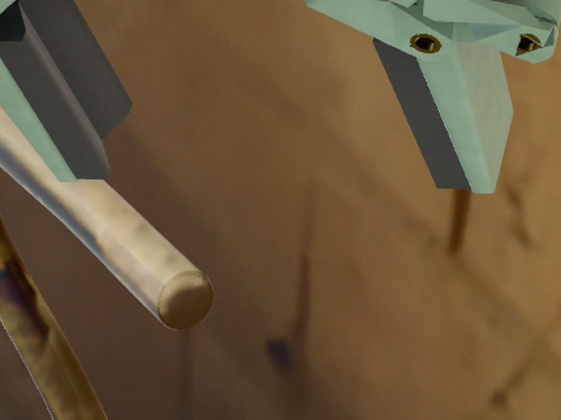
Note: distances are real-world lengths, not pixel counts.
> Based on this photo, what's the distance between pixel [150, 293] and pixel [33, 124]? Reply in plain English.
Approximately 22.2 centimeters.
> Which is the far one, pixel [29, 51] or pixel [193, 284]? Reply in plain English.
Looks like pixel [193, 284].
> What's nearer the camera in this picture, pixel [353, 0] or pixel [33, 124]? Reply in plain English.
That would be pixel [353, 0].
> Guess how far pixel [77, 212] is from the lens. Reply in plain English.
I'd say 80.3 centimeters.
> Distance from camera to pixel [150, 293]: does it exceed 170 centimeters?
no
